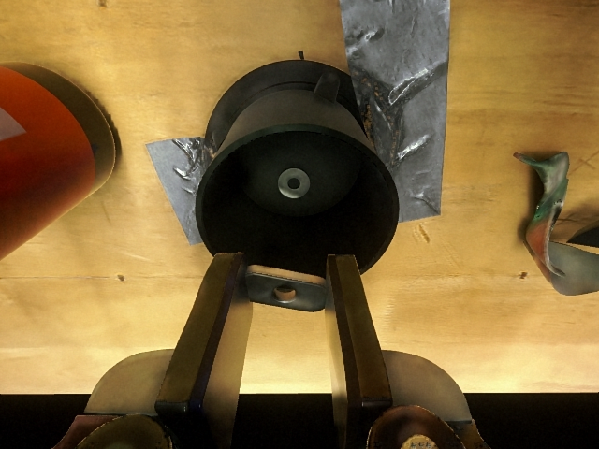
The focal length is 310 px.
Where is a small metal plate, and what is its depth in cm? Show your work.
Pixel: (307, 292)
Edge pixels: (246, 281), (325, 295)
Apparent span = sqrt((325 - 246)^2 + (295 - 281)^2) = 80 px
Real span ≈ 2.0 cm
Distance = focal length * real span / apparent span = 310 * 2.0 / 80 = 7.8 cm
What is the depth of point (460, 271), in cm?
21.9
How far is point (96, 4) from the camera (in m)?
0.139
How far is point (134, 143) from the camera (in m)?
0.173
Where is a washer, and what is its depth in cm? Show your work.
Pixel: (300, 192)
Edge pixels: (277, 182), (310, 182)
Apparent span = 310 - 277 = 33 px
Real span ≈ 1.9 cm
Distance = focal length * real span / apparent span = 310 * 1.9 / 33 = 17.8 cm
